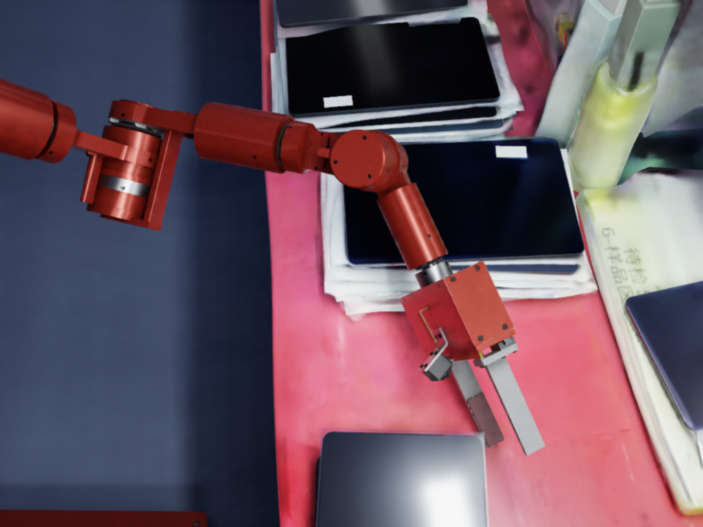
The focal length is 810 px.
How far back from the lens is the stack tablet @ (445, 53)? Use m.
=> 1.108
How far back from the lens is the spot at (322, 374)? Use m.
=> 0.931
How far back from the lens is the spot at (569, 467)? Use m.
=> 0.867
